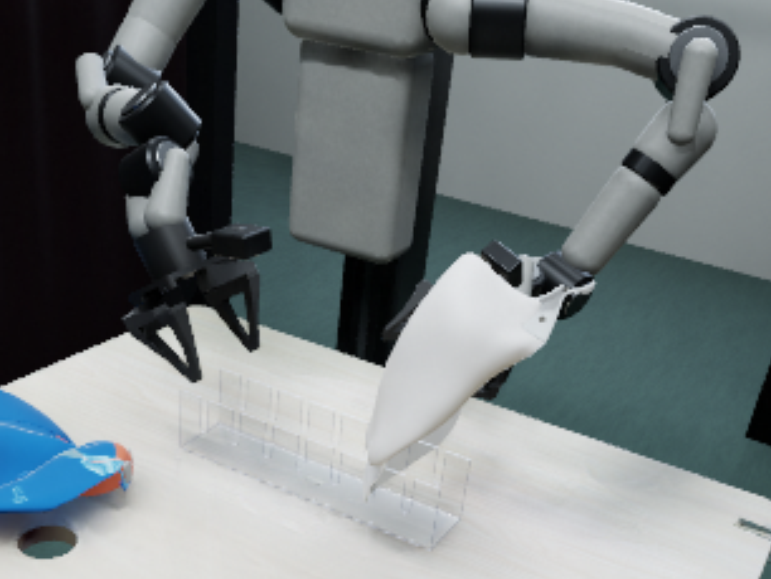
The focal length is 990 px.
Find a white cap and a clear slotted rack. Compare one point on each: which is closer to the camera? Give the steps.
White cap: pixel (454, 336), depth ≈ 77.3 cm
Clear slotted rack: pixel (275, 444), depth ≈ 95.9 cm
Comparison: 77.3 < 95.9
Answer: white cap
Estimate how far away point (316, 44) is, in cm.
129.8
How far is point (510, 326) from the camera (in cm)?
79.8
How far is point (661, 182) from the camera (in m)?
1.108
